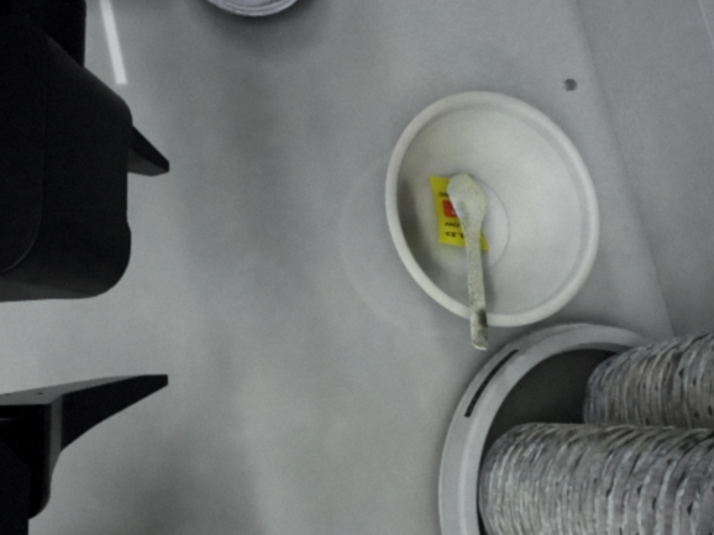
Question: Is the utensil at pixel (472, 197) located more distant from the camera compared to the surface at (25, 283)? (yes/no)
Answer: Yes.

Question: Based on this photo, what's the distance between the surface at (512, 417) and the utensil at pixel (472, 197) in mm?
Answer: Around 151 mm.

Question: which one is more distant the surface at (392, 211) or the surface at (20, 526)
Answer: The surface at (392, 211).

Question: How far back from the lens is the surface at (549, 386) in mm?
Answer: Around 436 mm.

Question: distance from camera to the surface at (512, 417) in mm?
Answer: Around 423 mm.

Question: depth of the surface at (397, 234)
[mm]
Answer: Around 383 mm.

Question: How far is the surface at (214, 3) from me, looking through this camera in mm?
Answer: Around 414 mm.

